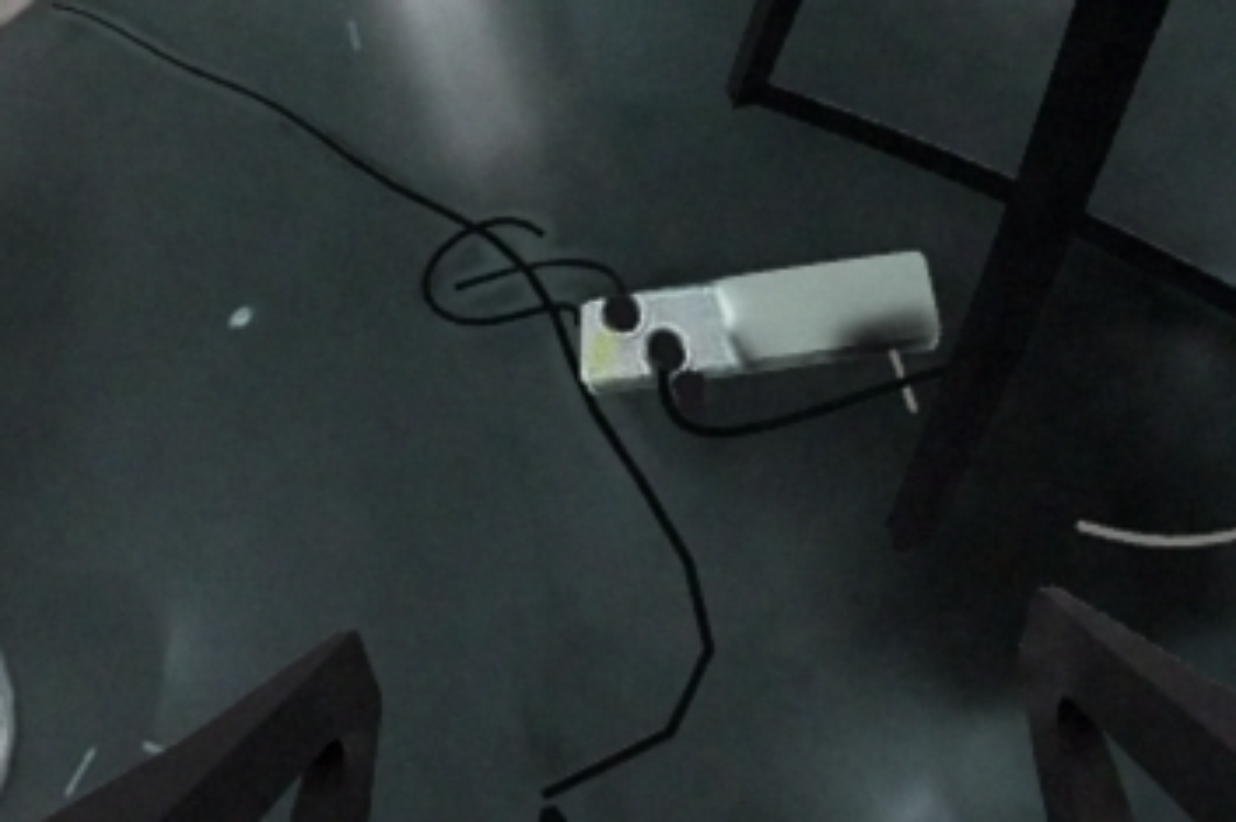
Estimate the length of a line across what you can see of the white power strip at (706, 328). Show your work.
Actual size ≈ 34.0 cm
Endpoints: (581, 346), (934, 298)
Size in pixels = √((934 - 581)² + (346 - 298)²) = 356 px
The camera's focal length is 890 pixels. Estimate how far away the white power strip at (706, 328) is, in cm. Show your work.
Depth = focal length × actual size / size in pixels = 890 × 34.0 / 356 = 85.0 cm
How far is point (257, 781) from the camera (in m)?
0.081
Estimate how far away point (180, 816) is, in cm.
6.7
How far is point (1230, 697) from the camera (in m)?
0.075
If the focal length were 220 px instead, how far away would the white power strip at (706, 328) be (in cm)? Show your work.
Depth = focal length × actual size / size in pixels = 220 × 34.0 / 356 = 21.0 cm
